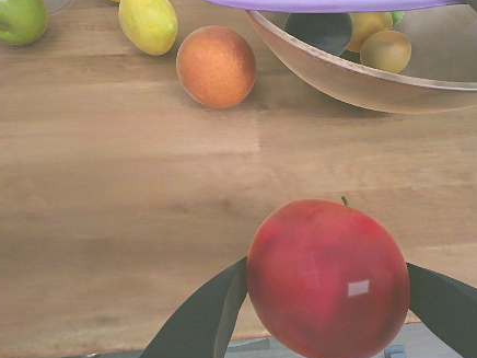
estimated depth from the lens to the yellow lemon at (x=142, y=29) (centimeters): 29.5
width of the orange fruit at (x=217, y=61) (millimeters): 73
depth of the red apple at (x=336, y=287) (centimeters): 10.2
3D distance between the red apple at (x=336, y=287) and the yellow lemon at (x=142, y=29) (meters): 0.315
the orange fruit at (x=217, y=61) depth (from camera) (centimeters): 23.6
